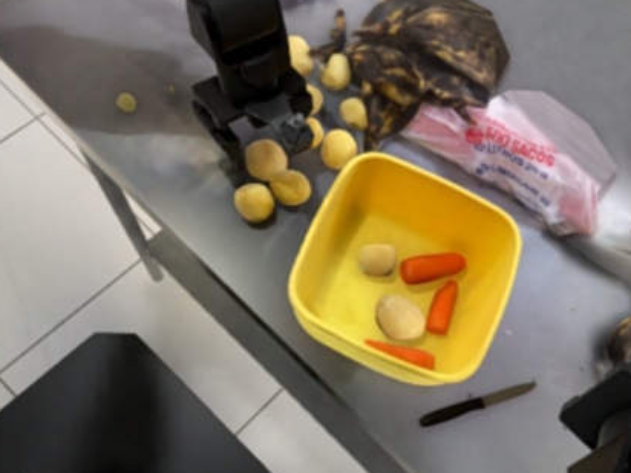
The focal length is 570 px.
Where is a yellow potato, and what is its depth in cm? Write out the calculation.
Location: (265, 159)
Endpoints: (245, 159), (286, 159)
Size in pixels = 286 - 245 = 41 px
Actual size ≈ 4.7 cm
Distance = focal length * actual size / size in pixels = 570 * 4.7 / 41 = 65.3 cm
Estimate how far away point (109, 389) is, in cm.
124.9
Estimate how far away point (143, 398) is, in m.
1.254
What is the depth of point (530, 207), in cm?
71.1
